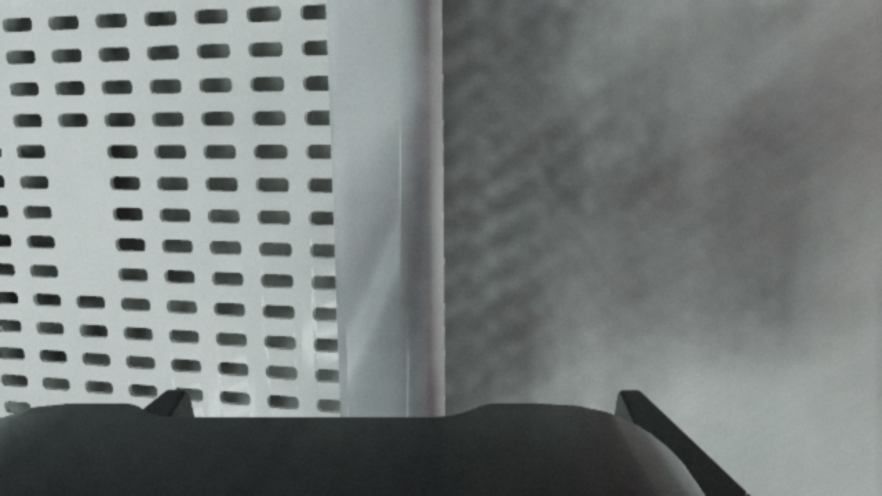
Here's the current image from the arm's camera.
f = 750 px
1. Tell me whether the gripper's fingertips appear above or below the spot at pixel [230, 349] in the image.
Below
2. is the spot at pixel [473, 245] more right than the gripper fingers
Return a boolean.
True
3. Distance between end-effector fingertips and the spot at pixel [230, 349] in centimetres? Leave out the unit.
9.4
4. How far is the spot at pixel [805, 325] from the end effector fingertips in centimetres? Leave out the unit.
11.6
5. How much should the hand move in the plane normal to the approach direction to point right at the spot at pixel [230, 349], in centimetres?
left 5.7 / down 3.6
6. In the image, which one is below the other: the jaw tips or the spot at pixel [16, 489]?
The spot at pixel [16, 489]
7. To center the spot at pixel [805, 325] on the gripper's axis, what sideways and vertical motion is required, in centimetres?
right 10.5 / down 1.3
